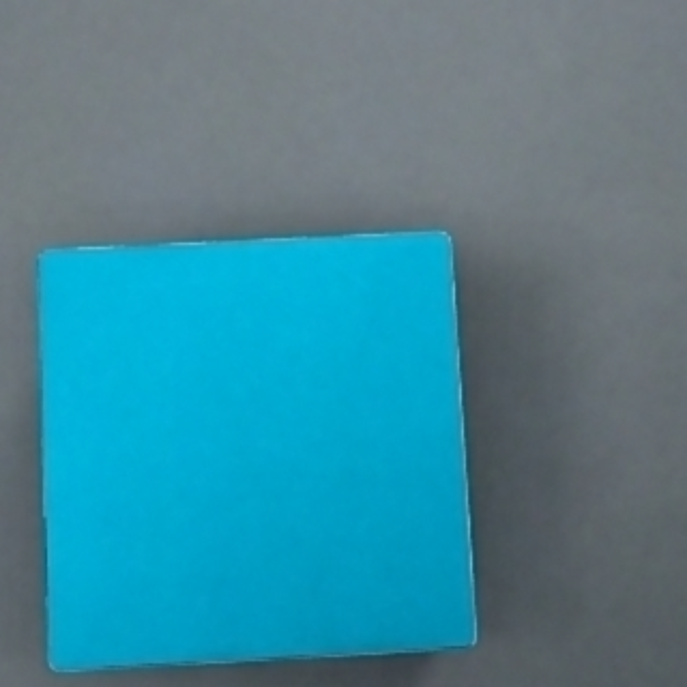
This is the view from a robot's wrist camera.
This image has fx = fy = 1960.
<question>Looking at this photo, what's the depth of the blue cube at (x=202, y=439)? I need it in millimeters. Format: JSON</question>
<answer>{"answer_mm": 185}</answer>
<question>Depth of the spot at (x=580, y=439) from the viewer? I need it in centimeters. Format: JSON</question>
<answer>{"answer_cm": 22.6}</answer>
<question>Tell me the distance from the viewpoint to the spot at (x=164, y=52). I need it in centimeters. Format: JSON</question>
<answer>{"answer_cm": 23.2}</answer>
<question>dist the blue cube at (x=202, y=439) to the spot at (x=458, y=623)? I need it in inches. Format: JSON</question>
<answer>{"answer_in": 1.2}</answer>
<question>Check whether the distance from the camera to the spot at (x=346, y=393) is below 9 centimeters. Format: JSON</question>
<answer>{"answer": false}</answer>
